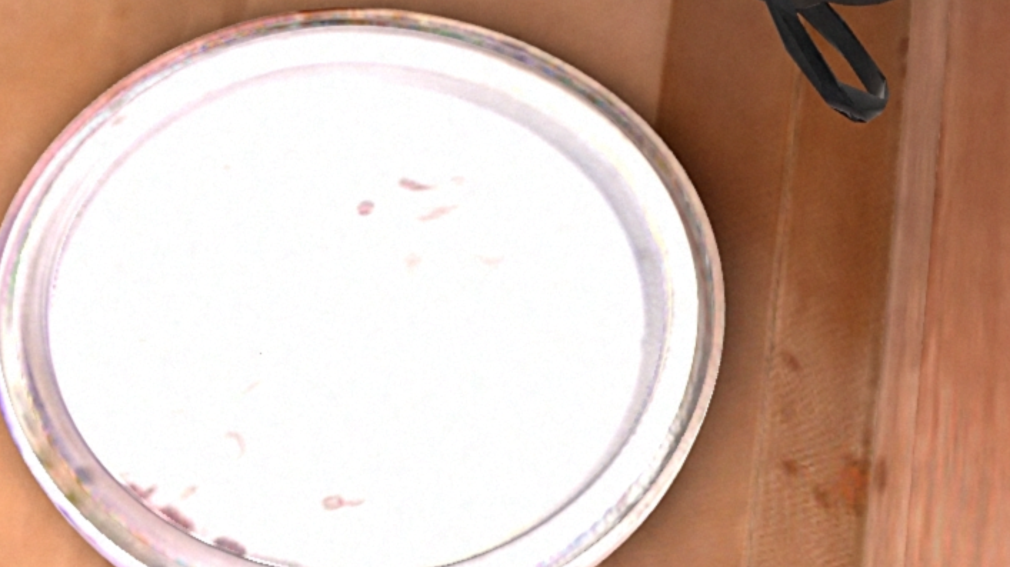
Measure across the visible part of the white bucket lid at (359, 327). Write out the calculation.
Real size ≈ 18.7 cm
Opposite edges: (7, 210), (694, 439)
Size in the image = √((694 - 7)² + (439 - 210)²) = 724 px
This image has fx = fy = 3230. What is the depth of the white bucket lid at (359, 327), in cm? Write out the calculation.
Distance from the camera = focal length × real size / size in the image = 3230 × 18.7 / 724 = 83.4 cm
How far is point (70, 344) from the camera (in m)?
0.813
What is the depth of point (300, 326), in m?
0.810
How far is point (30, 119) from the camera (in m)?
0.857
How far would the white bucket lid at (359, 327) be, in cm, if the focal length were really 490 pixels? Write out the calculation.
Distance from the camera = focal length × real size / size in the image = 490 × 18.7 / 724 = 12.7 cm
